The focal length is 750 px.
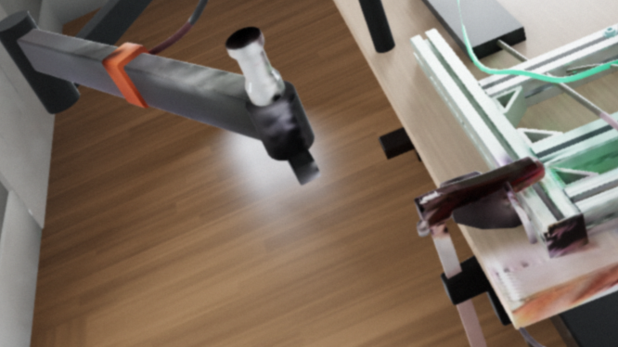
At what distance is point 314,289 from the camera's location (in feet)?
5.91

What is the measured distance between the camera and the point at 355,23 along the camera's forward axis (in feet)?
3.93

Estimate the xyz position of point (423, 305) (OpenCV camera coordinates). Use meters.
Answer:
(0.248, 0.287, 1.653)

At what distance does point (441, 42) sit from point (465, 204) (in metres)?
0.32

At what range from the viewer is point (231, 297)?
6.156 feet

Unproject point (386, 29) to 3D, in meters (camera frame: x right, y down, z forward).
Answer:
(0.110, -0.206, 1.080)

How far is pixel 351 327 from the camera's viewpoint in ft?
5.49

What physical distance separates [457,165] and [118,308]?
1.37 meters

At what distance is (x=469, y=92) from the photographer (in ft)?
2.93

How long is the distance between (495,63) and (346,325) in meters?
0.86

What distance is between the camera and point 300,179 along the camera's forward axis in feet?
1.07

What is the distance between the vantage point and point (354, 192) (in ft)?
6.65

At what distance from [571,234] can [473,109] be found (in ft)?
0.70

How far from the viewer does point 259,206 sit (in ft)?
6.96

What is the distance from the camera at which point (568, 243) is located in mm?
706

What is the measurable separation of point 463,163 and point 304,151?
21.87 inches

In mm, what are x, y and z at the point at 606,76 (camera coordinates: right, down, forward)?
(343, -112, 887)

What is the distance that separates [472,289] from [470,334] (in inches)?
3.02
